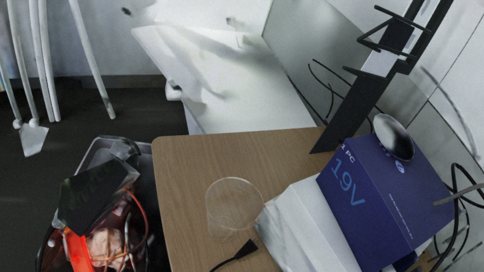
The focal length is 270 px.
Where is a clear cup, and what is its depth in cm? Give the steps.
Position in the image: (232, 207)
Endpoints: (231, 176), (238, 235)
Size in pixels = sqrt((238 - 231)**2 + (235 - 176)**2) = 59 px
True size ~ 9.9 cm
Distance from the camera = focal length * true size / size in pixels = 270 * 9.9 / 59 = 45.3 cm
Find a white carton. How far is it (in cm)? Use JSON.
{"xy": [340, 262], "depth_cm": 33.9}
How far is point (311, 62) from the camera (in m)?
1.125
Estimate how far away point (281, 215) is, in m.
0.457
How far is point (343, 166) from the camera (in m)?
0.382
